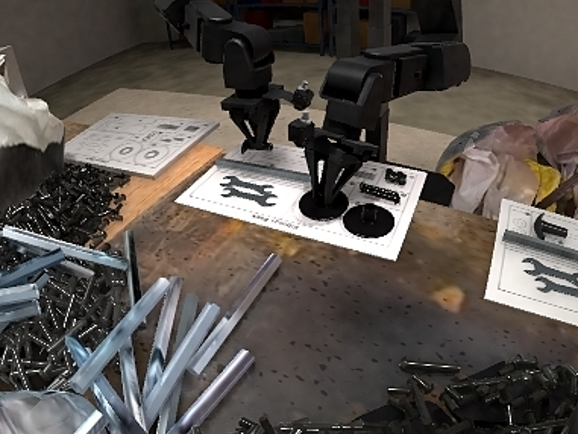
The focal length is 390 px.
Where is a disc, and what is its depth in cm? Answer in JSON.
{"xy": [317, 208], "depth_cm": 58.2}
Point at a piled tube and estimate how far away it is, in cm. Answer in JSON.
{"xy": [185, 431], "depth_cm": 31.7}
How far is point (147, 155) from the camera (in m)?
0.742
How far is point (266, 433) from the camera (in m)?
0.304
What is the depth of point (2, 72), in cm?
82.3
